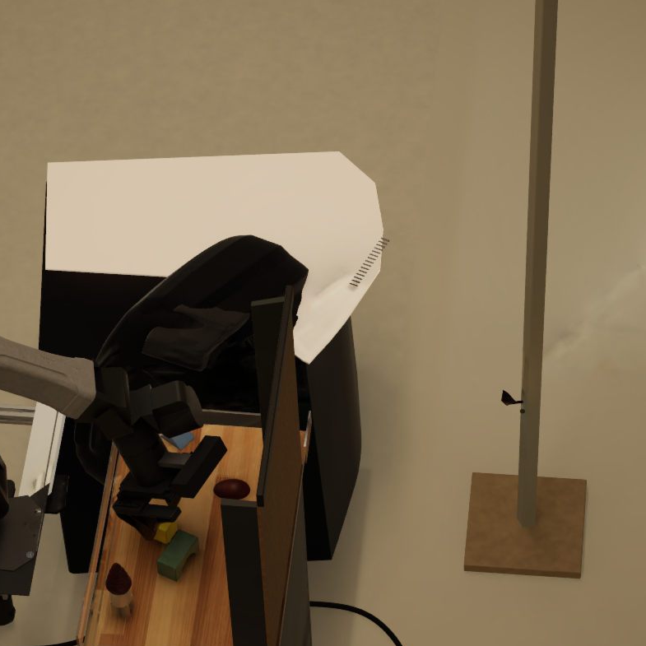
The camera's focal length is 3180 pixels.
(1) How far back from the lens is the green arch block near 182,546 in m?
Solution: 4.25
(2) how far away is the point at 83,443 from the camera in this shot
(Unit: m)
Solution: 4.61
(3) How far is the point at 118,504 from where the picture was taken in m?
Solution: 4.21
